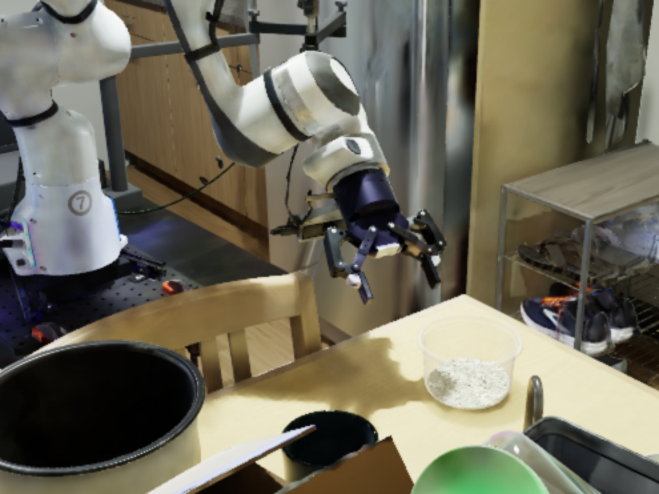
Input: Could you figure out which of the spot at x=573, y=103 and the plastic bowl at x=443, y=382 is farther away?
Output: The spot at x=573, y=103
Input: So how far away from us is the spot at x=48, y=381 in this picture, in cm? Round it.
Output: ~100 cm
Input: Need depth of the spot at x=643, y=261 from the camera. [cm] Round it.
Output: ~231 cm
